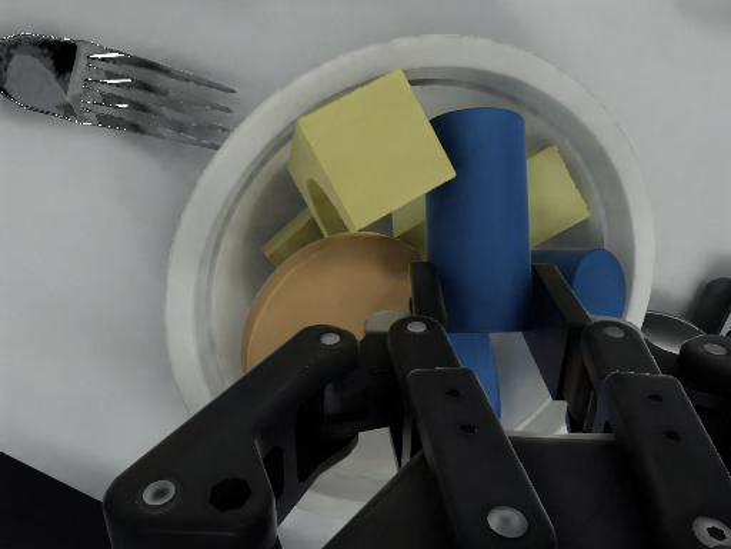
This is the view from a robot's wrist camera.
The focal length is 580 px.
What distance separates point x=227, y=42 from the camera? From the lens, point x=227, y=42 is about 0.191 m away.
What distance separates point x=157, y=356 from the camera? From the lens, point x=157, y=356 is about 0.219 m away.
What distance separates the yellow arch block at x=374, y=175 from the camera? From the lens, the yellow arch block at x=374, y=175 is about 0.141 m away.
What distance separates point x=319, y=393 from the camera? From the lens, point x=319, y=393 is about 0.118 m away.
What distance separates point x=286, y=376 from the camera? From the lens, point x=286, y=376 is about 0.106 m away.
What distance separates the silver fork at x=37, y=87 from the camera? From the lens, the silver fork at x=37, y=87 is about 0.176 m away.
